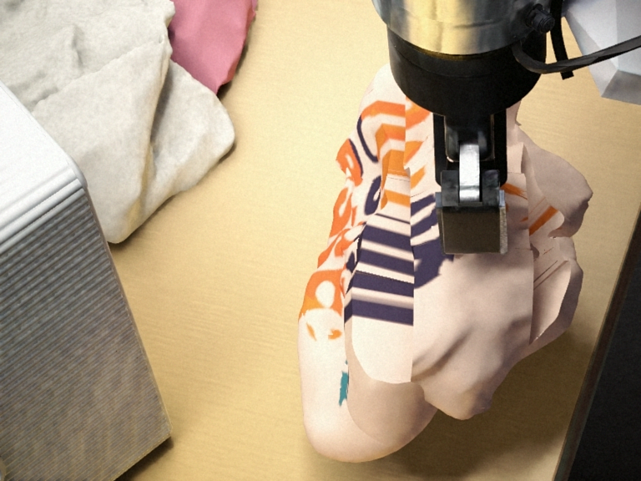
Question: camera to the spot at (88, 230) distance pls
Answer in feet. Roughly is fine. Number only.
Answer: 4

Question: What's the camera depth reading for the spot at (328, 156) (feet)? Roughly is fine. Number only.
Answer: 5

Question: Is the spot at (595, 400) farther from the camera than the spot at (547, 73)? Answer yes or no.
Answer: Yes.

